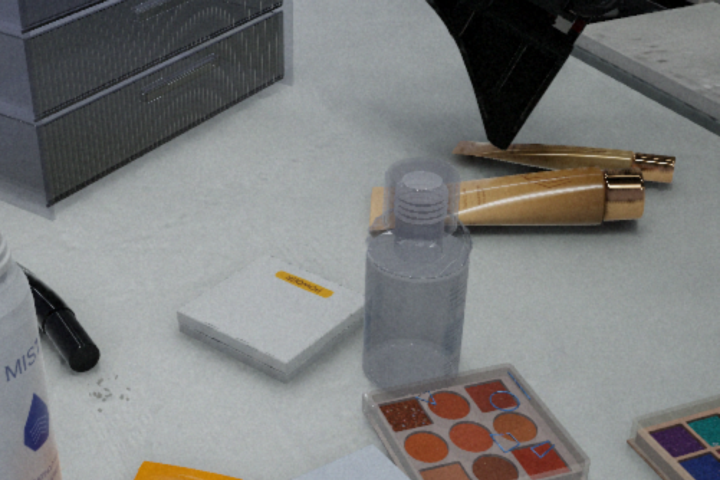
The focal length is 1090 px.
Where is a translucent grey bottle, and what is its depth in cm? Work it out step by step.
Position in the image: (403, 291)
Edges: (363, 301), (465, 304)
Size in pixels = √((465 − 363)² + (304 − 301)²) = 102 px
True size ≈ 4.4 cm
Depth = focal length × true size ÷ size in pixels = 1090 × 4.4 ÷ 102 = 47.0 cm
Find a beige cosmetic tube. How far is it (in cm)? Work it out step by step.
Position in the image: (559, 201)
Edges: (531, 172), (531, 225)
Size in pixels = 225 − 172 = 53 px
True size ≈ 3.1 cm
Depth = focal length × true size ÷ size in pixels = 1090 × 3.1 ÷ 53 = 63.8 cm
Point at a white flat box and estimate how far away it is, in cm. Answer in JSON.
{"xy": [298, 318], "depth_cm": 52.5}
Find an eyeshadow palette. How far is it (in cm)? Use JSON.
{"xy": [453, 443], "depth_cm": 44.7}
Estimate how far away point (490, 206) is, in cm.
60.7
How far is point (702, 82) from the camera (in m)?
0.76
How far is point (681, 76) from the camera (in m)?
0.76
